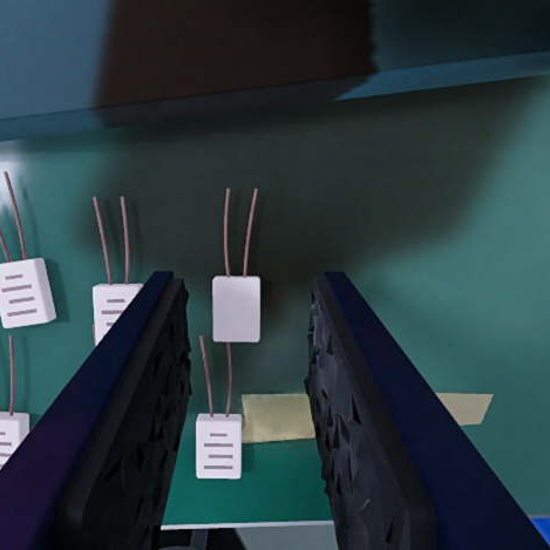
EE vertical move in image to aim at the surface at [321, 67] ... Up.
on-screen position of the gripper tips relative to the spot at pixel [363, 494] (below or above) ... Above.
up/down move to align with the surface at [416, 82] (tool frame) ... 4.7cm up.
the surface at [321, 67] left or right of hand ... Right.
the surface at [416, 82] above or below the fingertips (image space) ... Above.
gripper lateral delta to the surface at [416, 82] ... 3.4cm right.
